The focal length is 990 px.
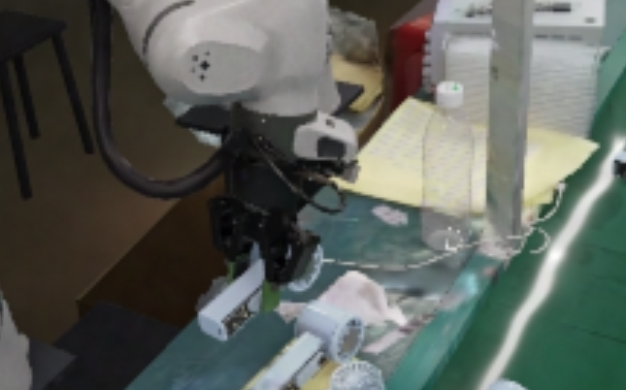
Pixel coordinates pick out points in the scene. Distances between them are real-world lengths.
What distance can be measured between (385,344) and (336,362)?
0.072 metres

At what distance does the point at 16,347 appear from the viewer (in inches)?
43.96

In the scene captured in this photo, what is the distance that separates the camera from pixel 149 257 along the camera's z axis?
1940 millimetres

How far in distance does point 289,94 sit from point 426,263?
1.365 feet

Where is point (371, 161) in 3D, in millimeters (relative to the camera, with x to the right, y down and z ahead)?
(87, -51, 1493)

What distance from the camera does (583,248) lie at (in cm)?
134.0

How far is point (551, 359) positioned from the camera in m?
1.166

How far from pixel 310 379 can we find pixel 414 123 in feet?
1.896

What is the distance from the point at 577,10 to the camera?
159.5 centimetres

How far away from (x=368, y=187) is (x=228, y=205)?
0.414 m

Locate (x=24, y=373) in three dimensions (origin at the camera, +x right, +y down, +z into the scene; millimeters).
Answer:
(-327, 203, 1121)

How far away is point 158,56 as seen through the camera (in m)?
0.902

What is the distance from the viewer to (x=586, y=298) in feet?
4.116

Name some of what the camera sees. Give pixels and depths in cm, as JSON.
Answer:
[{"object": "white boxy machine", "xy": [449, 10], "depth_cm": 162.1}, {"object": "pale blue fan", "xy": [310, 353], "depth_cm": 110.2}, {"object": "clear plastic bottle", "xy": [438, 228], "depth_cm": 128.7}]

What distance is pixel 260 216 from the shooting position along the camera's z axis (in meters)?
1.033

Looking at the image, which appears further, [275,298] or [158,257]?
[158,257]

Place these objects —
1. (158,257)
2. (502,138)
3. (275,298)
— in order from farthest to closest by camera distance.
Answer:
(158,257) → (502,138) → (275,298)
